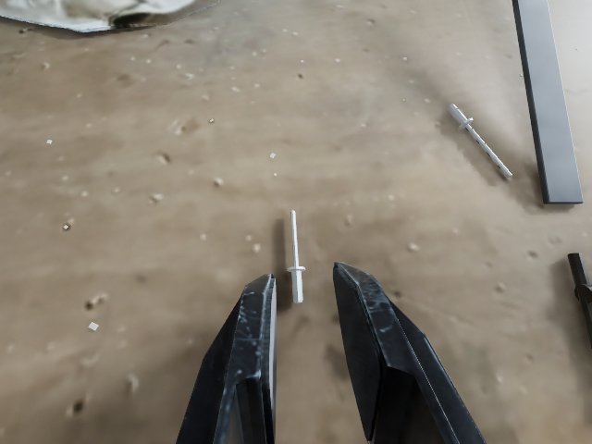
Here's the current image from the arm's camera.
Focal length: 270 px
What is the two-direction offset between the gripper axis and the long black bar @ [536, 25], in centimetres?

Right 12.7 cm / up 9.7 cm.

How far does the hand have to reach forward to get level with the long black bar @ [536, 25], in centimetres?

About 7.8 cm.

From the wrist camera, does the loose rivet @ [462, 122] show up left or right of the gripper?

Right.

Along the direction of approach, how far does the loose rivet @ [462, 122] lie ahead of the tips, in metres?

About 0.060 m.

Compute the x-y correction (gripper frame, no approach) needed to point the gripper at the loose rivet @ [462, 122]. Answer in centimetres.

Right 8.8 cm / up 5.1 cm.

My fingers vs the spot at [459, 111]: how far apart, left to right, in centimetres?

Right 8.7 cm.

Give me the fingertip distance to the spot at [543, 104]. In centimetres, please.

About 14.7 cm.

